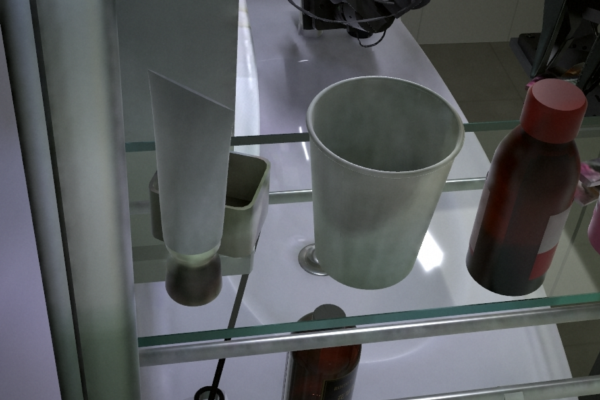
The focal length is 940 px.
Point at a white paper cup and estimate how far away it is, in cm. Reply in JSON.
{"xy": [357, 196], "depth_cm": 39.2}
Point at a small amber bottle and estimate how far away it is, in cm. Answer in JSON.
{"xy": [523, 178], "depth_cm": 39.7}
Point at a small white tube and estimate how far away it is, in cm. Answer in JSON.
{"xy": [180, 114], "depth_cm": 36.1}
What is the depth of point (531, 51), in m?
1.277
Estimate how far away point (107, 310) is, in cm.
35.2
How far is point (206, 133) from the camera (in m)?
0.359
